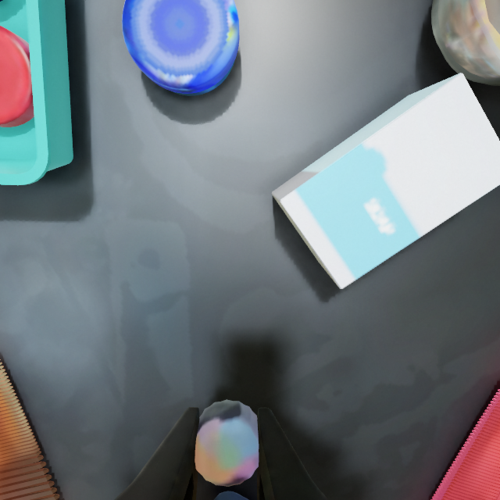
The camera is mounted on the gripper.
how far left right up down to get on the white box at [459, 149]
Use cm. Digits only. Count left and up as positive.
Answer:
(-7.2, +6.5)
How far is it, along the gripper's heading, from the fingertips to the white box at [459, 149] in cm? Digits only.
Answer:
4.6
